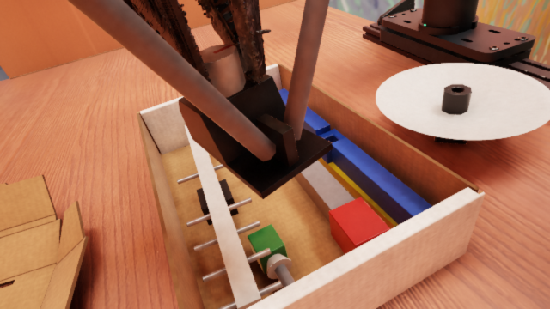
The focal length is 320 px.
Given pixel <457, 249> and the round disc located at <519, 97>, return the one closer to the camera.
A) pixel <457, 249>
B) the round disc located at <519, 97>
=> A) pixel <457, 249>
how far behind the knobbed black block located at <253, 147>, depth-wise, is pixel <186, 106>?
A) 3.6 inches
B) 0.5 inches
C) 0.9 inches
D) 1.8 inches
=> C) 0.9 inches
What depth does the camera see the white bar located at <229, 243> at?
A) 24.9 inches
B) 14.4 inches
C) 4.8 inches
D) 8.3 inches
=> D) 8.3 inches
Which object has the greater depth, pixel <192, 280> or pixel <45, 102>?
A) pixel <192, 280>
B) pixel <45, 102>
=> B) pixel <45, 102>
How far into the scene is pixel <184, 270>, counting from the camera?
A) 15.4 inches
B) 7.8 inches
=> B) 7.8 inches
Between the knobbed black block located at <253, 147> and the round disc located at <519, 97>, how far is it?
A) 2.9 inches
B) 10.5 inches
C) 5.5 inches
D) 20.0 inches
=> B) 10.5 inches
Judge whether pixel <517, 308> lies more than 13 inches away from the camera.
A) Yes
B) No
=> B) No
